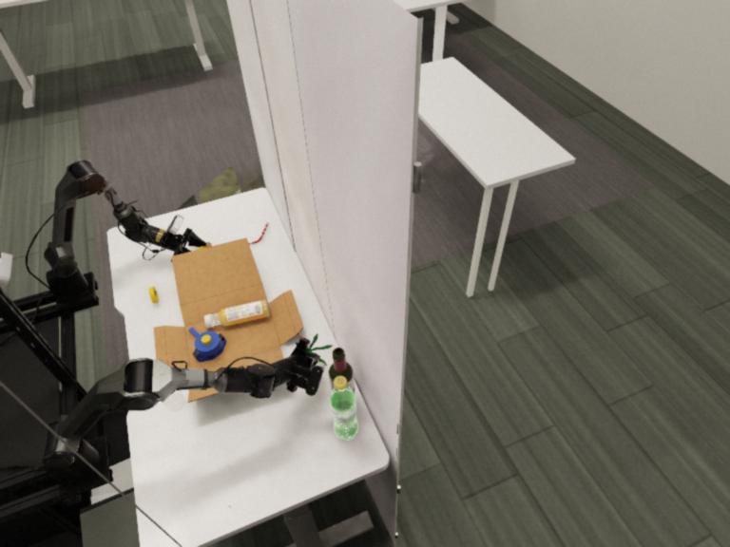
The actual distance between the blue round toy at (207, 341) and the green soda bottle at (347, 407) is close to 0.50 meters.
The camera's distance to the green soda bottle at (347, 407) comes out to 1.18 meters.
A straight line from the orange juice bottle at (232, 313) to the spot at (157, 344) would be 0.22 meters long.
